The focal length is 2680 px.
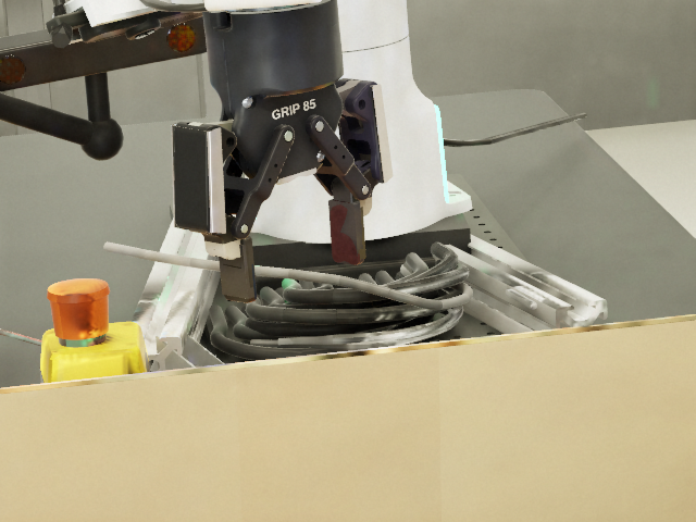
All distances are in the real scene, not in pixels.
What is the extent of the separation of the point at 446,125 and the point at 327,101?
111.1 cm

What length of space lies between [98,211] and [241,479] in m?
1.112

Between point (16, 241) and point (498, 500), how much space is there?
1046mm

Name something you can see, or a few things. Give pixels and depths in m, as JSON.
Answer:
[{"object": "coiled cable", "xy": [433, 305], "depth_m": 1.844}]

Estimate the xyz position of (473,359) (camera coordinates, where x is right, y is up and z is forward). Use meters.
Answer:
(0.060, -0.047, 1.281)

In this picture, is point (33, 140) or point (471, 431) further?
point (33, 140)

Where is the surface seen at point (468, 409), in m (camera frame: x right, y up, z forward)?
(0.058, -0.072, 1.292)

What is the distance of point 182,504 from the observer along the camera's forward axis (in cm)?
128.5

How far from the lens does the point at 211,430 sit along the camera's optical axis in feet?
4.175

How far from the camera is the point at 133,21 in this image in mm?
1502

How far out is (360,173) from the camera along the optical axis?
5.020 feet

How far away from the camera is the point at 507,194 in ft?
7.687

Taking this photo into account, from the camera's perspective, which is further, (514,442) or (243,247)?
(243,247)

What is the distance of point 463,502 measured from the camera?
4.311 ft

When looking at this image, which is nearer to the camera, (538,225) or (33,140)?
(538,225)

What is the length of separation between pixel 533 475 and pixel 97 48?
0.638m

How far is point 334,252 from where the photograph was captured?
1554 mm

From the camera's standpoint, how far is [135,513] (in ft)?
4.209
